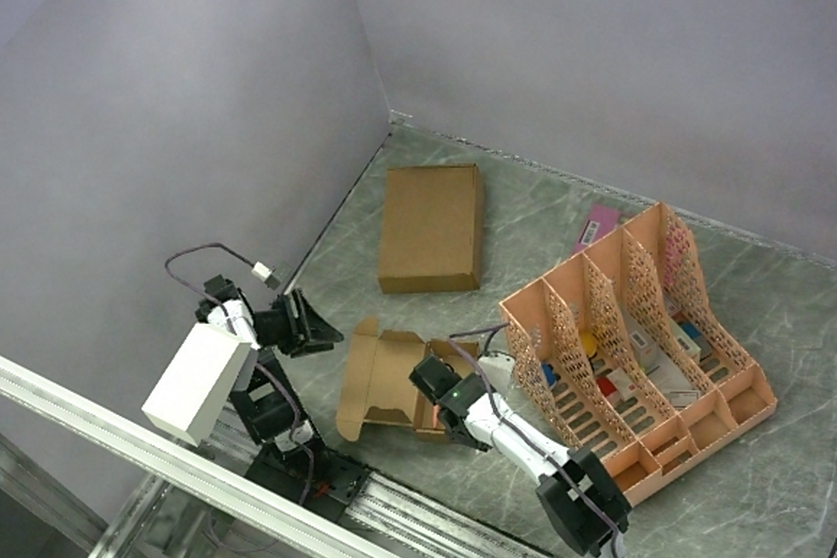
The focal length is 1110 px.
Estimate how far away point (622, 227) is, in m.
1.834
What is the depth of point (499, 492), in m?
1.948
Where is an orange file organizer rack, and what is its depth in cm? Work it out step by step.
Location: (578, 276)
Edge pixels: (572, 257), (701, 460)
Span in pixels = sqrt((701 - 572)**2 + (460 - 257)**2) = 241 px
True span ~ 40.5 cm
Depth = focal length * true span / span in pixels = 1110 * 40.5 / 241 = 186.5 cm
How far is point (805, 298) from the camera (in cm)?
201.0
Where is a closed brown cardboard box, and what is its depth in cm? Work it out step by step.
Location: (422, 224)
Edge pixels: (381, 227), (482, 231)
Span in pixels = sqrt((482 - 381)**2 + (231 - 227)**2) = 101 px
True span ~ 19.8 cm
Depth = focal length * true span / span in pixels = 1110 * 19.8 / 101 = 217.6 cm
